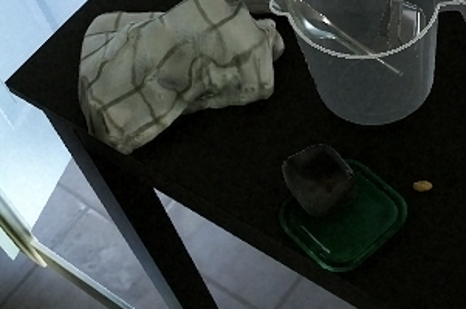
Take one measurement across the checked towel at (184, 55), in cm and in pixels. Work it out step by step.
Real span ≈ 20.6 cm
Endpoints: (79, 98), (273, 20)
Span in pixels = √((273 - 79)² + (98 - 20)²) = 209 px
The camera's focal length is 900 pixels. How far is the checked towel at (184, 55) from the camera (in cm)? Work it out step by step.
Depth = focal length × real span / span in pixels = 900 × 20.6 / 209 = 88.7 cm
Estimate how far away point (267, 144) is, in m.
0.828
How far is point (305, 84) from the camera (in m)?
0.862
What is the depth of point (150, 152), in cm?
85.1
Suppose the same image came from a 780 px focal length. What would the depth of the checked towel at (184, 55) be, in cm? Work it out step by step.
Depth = focal length × real span / span in pixels = 780 × 20.6 / 209 = 76.9 cm
